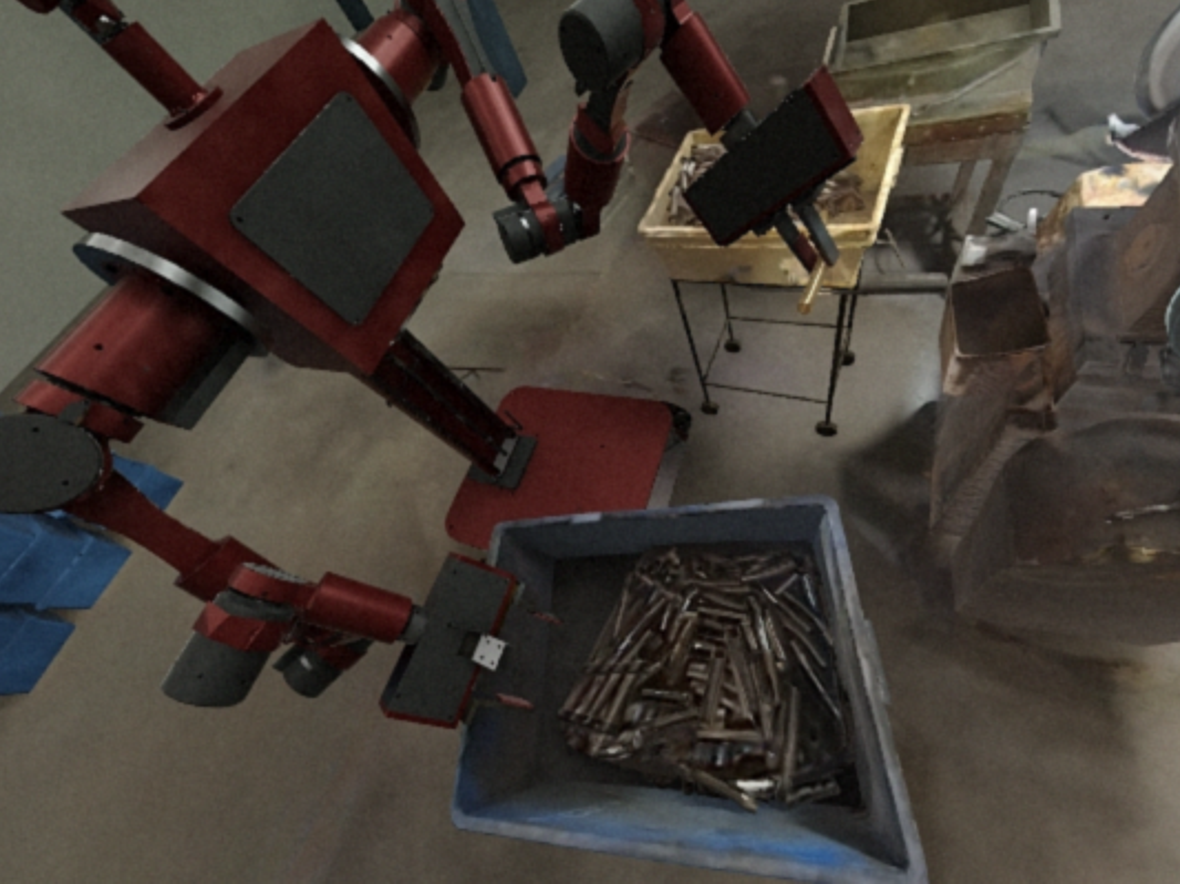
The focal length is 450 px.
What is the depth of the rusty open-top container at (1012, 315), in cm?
81.2
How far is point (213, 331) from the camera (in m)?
0.499
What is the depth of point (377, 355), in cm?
62.6
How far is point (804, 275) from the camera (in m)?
0.924
